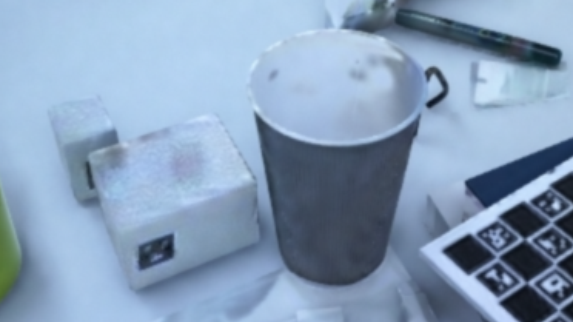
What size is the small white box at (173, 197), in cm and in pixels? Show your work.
Physical span ~ 9.3 cm
Endpoints: (104, 224), (249, 169)
Apparent span = sqrt((249 - 104)**2 + (224 - 169)**2) = 155 px
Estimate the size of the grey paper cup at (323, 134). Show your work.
Physical span ~ 15.0 cm
Endpoints: (288, 269), (352, 30)
Apparent span = sqrt((352 - 288)**2 + (269 - 30)**2) = 247 px
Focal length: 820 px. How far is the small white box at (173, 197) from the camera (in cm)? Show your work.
Depth = focal length * physical span / apparent span = 820 * 9.3 / 155 = 49.2 cm
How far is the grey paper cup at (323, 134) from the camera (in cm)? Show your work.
Depth = focal length * physical span / apparent span = 820 * 15.0 / 247 = 49.8 cm
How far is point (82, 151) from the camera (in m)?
0.520
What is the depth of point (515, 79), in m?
0.661
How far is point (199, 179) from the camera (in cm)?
48.7
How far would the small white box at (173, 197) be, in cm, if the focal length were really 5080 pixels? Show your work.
Depth = focal length * physical span / apparent span = 5080 * 9.3 / 155 = 304.8 cm
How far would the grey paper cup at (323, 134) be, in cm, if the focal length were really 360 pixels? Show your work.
Depth = focal length * physical span / apparent span = 360 * 15.0 / 247 = 21.9 cm
